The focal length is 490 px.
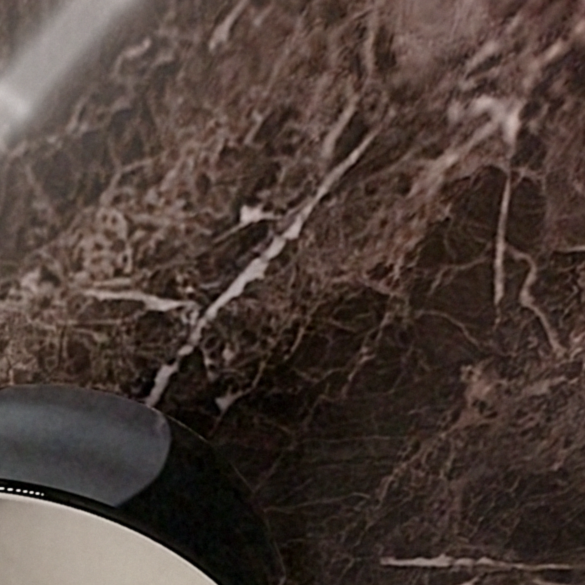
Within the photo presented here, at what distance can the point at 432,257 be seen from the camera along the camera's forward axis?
0.177 meters

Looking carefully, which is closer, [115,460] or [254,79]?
[115,460]

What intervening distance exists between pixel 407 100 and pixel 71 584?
184mm

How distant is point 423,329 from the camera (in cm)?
18.4

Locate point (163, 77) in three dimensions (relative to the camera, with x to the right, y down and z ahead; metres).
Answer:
(-0.041, -0.068, 0.156)

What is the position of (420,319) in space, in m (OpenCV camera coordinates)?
(0.047, 0.010, 0.183)

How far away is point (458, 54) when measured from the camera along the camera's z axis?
16.1 centimetres

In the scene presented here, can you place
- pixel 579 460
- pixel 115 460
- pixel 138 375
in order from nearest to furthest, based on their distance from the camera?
pixel 115 460 < pixel 138 375 < pixel 579 460

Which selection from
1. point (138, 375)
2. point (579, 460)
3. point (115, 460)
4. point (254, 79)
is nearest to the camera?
point (115, 460)

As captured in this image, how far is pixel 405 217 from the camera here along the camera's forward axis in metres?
0.173

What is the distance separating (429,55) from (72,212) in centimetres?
12.7

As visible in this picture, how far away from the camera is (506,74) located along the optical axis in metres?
0.163

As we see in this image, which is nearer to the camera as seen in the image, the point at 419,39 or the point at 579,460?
the point at 419,39

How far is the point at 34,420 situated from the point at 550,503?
0.208 m

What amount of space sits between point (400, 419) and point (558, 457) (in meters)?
0.068

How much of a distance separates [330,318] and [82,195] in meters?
0.096

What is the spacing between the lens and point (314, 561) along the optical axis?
21.0cm

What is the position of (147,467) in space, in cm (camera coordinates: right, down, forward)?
(-2.7, 3.2, 8.8)

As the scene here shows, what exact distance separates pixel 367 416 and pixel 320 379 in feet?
0.082

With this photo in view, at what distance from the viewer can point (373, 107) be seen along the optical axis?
6.41 inches

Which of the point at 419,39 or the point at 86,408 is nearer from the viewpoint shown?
the point at 86,408

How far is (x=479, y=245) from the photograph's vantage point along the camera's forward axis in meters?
0.177

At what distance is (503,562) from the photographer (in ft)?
0.708
